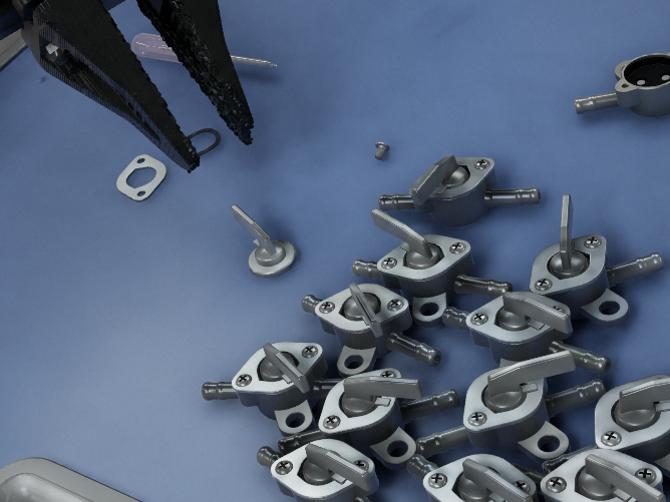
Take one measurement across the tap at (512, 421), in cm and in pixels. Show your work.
True size ≈ 2.5 cm
Endpoints: (498, 367), (520, 452)
Apparent size = √((520 - 498)² + (452 - 367)²) = 88 px
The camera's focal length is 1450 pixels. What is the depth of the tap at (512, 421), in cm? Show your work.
Depth = focal length × true size / apparent size = 1450 × 2.5 / 88 = 41.2 cm
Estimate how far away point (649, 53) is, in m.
0.54
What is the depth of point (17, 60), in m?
0.71
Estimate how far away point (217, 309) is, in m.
0.51
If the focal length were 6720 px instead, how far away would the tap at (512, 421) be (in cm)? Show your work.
Depth = focal length × true size / apparent size = 6720 × 2.5 / 88 = 190.9 cm
